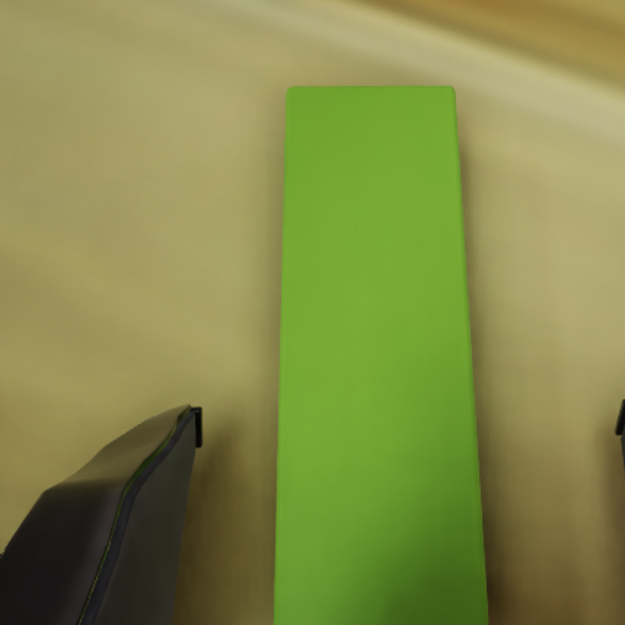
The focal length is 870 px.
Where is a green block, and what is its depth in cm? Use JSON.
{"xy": [362, 485], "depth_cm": 10.0}
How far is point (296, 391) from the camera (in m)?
0.104
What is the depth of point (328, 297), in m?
0.109
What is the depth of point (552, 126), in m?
0.136
